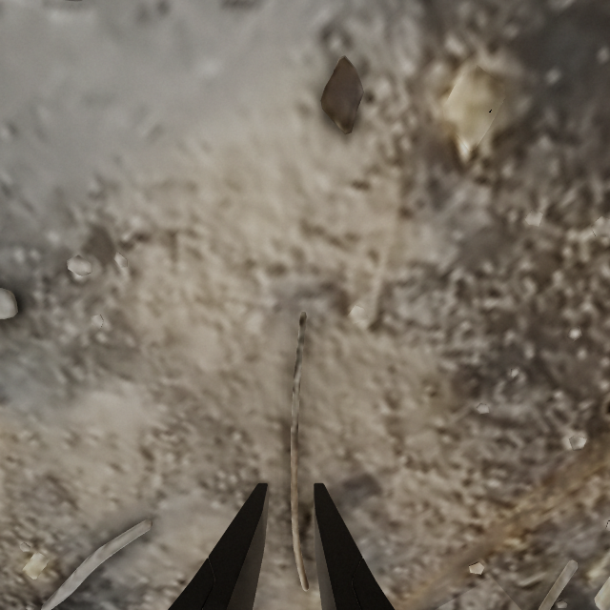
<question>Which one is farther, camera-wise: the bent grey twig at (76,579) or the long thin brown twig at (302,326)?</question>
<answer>The bent grey twig.</answer>
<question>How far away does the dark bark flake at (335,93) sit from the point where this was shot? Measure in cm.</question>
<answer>9.3 centimeters.</answer>
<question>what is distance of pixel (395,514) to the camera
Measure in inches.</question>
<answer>5.4 inches.</answer>
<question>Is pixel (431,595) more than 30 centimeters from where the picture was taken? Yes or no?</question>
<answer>No.</answer>
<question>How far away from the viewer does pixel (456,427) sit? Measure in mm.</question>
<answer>126 millimeters.</answer>
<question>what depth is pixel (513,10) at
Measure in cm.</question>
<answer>9.1 centimeters.</answer>
